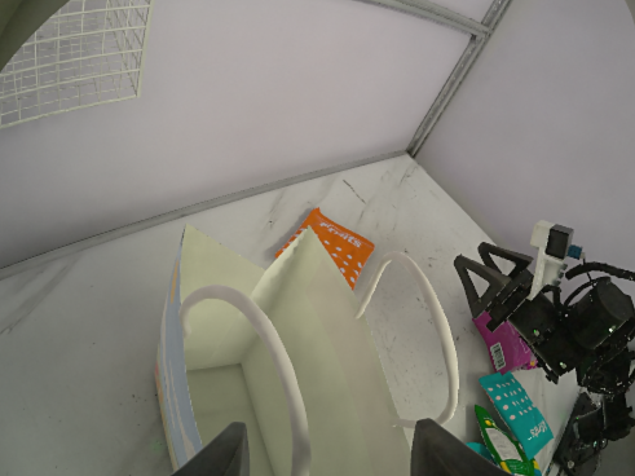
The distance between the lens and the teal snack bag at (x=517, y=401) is 49.3 cm.
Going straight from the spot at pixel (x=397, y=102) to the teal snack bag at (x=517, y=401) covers 62.3 cm.
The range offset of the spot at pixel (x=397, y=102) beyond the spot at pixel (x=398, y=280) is 10.6 cm.
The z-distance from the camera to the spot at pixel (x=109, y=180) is 41.5 cm.
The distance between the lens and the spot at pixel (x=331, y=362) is 25.3 cm.
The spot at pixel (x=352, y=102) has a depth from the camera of 62.9 cm.
